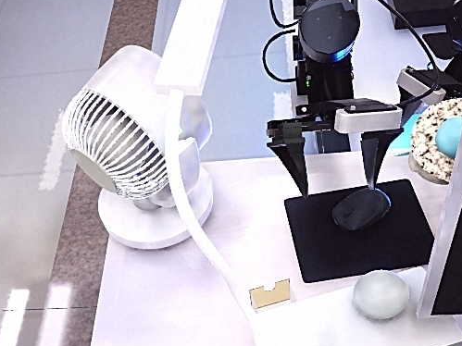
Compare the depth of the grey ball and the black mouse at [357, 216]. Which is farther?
the black mouse
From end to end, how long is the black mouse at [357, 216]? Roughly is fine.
approximately 10 cm
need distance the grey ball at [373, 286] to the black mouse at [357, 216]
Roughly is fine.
approximately 26 cm
